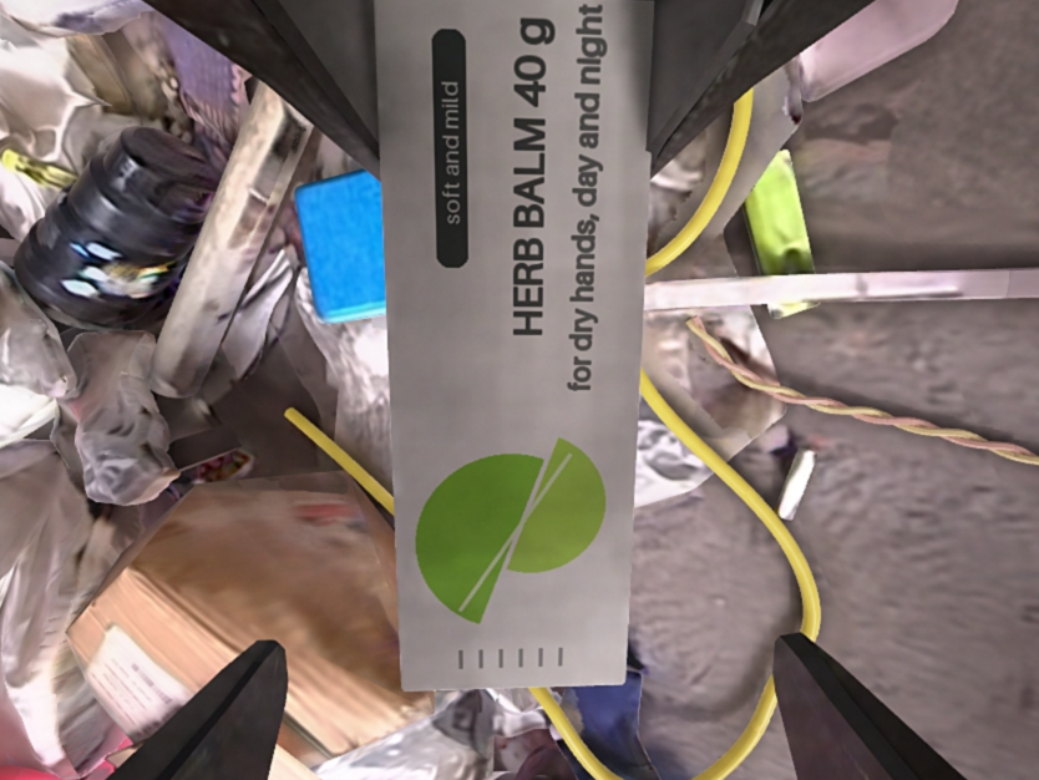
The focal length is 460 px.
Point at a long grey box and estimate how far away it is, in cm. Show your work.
Position in the image: (506, 409)
Edges: (386, 315), (642, 315)
Size in pixels = 642 - 386 = 256 px
True size ≈ 4.5 cm
Depth = focal length * true size / size in pixels = 460 * 4.5 / 256 = 8.1 cm
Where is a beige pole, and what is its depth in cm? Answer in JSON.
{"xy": [177, 366], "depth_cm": 29.0}
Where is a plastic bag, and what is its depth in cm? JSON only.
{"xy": [100, 444], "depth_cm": 25.0}
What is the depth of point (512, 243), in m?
0.080
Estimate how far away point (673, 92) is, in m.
0.065
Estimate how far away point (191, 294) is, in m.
0.274
